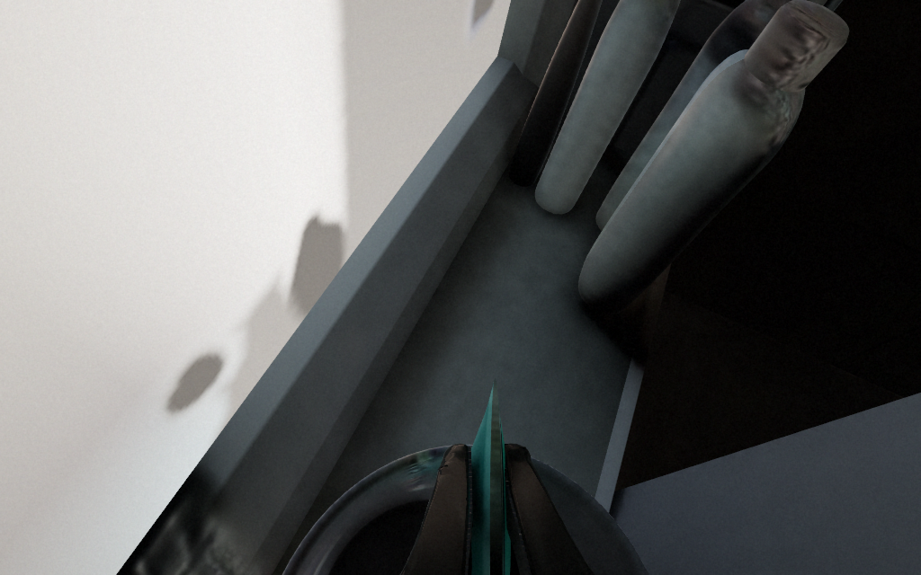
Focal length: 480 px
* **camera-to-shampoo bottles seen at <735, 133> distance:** 215 mm
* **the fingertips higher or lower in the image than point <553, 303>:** lower
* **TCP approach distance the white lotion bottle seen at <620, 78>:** 240 mm
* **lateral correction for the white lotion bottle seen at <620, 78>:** right
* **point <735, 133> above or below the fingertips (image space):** above
